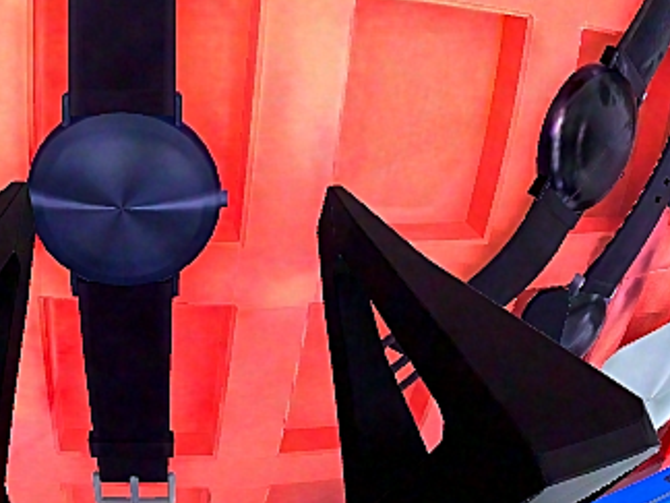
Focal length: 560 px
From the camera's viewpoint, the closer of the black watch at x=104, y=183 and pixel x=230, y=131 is the black watch at x=104, y=183.
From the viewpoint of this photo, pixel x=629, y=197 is 192 millimetres away.
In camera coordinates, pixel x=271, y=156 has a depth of 130 millimetres.
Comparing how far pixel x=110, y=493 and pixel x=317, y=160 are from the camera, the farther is pixel x=110, y=493.
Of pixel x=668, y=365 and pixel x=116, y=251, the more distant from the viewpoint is pixel x=668, y=365.
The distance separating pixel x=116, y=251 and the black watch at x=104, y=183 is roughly 17 millimetres.
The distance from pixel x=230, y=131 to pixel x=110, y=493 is 151 millimetres.
